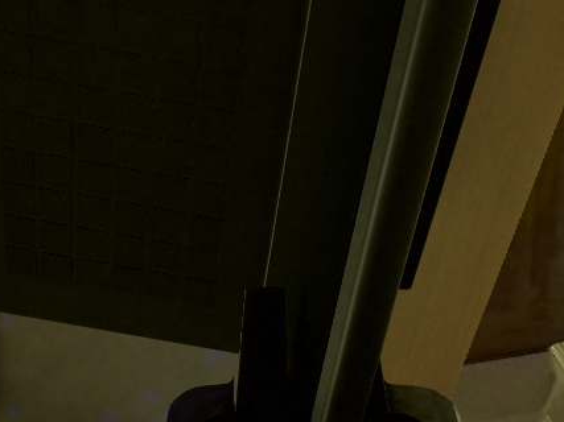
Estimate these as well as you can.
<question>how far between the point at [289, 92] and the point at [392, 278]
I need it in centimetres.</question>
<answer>About 23.9 centimeters.</answer>
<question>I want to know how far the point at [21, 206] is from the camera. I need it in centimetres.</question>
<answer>About 35.0 centimeters.</answer>
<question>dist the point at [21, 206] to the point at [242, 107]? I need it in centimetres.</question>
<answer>About 12.5 centimeters.</answer>
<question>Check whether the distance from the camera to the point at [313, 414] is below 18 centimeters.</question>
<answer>Yep.</answer>
